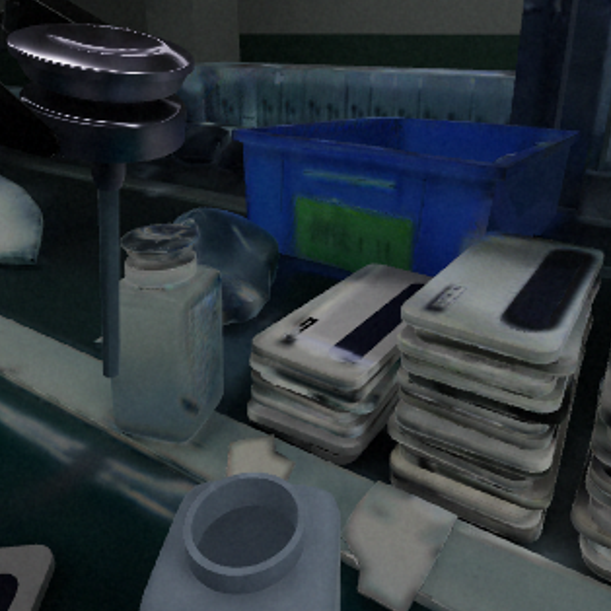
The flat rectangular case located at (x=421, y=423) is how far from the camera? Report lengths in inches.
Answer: 11.1
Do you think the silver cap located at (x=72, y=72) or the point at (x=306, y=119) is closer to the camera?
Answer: silver cap located at (x=72, y=72)
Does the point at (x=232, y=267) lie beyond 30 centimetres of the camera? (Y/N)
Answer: Y.
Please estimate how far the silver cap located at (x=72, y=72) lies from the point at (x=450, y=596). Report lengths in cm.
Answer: 24.5
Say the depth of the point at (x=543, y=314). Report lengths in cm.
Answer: 27.0
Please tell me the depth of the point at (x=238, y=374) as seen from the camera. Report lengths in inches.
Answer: 16.0
